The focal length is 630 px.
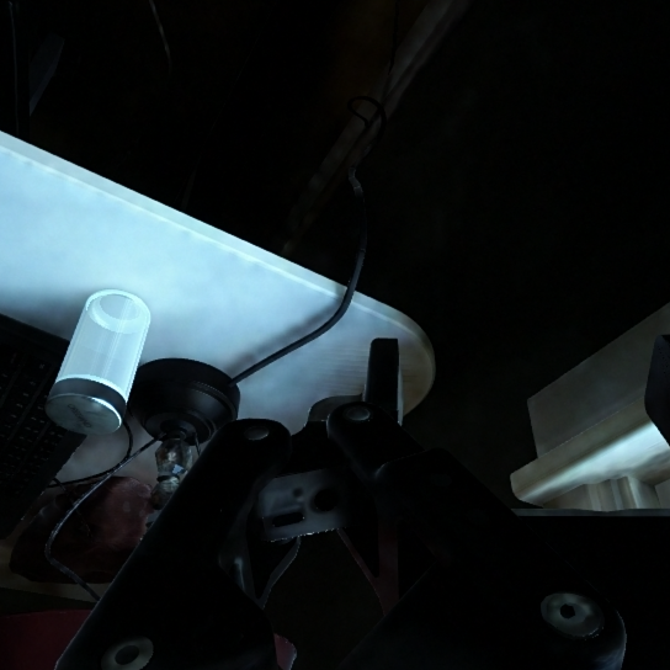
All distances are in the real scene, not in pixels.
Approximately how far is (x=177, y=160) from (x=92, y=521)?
0.752 m

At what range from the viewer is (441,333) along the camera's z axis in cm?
63.6

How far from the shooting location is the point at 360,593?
1.940 feet

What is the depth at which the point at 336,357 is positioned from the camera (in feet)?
1.590

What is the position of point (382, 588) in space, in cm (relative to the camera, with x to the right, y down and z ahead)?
(0.8, 4.4, 10.6)

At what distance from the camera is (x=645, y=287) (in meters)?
0.416

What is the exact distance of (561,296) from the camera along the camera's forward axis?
49.2 cm

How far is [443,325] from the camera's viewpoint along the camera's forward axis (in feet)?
2.090

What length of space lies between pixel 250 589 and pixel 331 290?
0.341 m

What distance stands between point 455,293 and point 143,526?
16.48 inches

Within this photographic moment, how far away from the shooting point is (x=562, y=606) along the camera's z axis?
68 mm

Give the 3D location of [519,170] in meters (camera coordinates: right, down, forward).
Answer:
(0.182, -0.161, 0.619)

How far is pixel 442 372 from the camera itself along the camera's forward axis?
1.988 feet

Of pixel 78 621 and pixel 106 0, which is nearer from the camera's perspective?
pixel 78 621

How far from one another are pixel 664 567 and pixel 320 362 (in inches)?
16.29

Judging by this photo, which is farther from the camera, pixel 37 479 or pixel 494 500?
pixel 37 479

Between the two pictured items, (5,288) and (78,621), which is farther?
(5,288)
